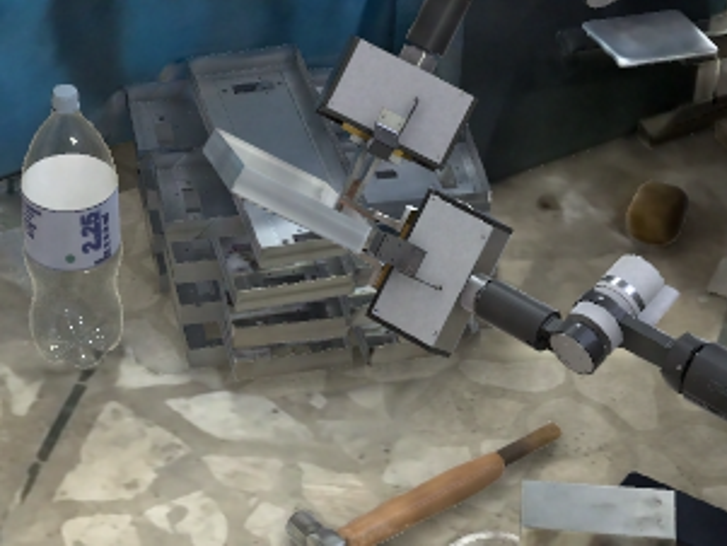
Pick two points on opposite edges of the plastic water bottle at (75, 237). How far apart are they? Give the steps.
Real span: about 10.6 cm
Opposite edges: (24, 241), (120, 235)
Span in the image = sqrt((120 - 24)^2 + (241 - 235)^2) = 96 px
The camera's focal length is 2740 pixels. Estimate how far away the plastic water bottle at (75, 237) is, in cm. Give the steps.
Depth = focal length * real span / span in the image = 2740 * 10.6 / 96 = 302.5 cm
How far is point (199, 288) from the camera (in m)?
3.298
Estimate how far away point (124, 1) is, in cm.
324.0
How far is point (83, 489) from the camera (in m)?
3.023
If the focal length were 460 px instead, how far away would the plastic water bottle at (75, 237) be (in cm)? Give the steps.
Depth = focal length * real span / span in the image = 460 * 10.6 / 96 = 50.8 cm
